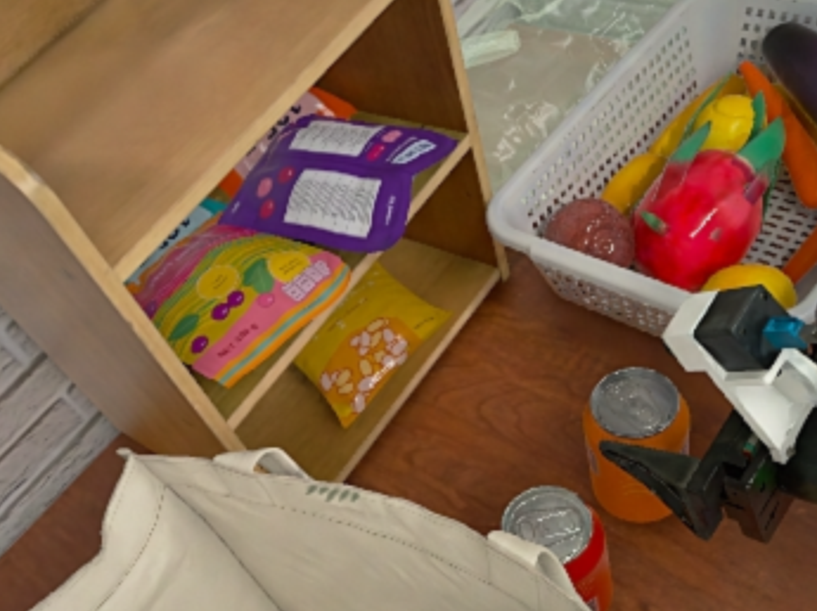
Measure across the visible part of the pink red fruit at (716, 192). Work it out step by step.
Actual size ≈ 8.8 cm
Opposite edges: (667, 160), (762, 222)
Size in the image = √((762 − 667)² + (222 − 160)²) = 113 px
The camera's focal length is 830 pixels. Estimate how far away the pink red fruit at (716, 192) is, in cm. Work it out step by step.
Depth = focal length × actual size ÷ size in the image = 830 × 8.8 ÷ 113 = 64.6 cm
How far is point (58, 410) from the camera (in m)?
0.802
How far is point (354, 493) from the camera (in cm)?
41.9
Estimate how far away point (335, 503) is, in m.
0.432
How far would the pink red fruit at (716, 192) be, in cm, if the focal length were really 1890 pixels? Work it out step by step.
Depth = focal length × actual size ÷ size in the image = 1890 × 8.8 ÷ 113 = 147.2 cm
